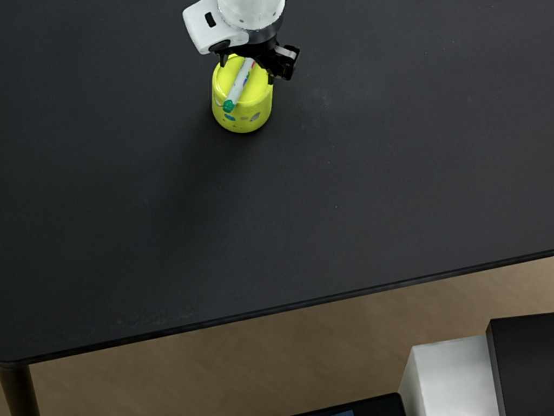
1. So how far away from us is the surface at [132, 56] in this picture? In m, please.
Approximately 2.97 metres
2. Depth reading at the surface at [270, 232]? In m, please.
Approximately 2.88 metres
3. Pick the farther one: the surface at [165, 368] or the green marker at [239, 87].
The surface at [165, 368]
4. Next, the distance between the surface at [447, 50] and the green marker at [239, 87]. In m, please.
Approximately 0.35 metres
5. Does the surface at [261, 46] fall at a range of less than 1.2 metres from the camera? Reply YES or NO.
NO
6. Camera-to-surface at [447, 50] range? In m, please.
Approximately 2.99 metres
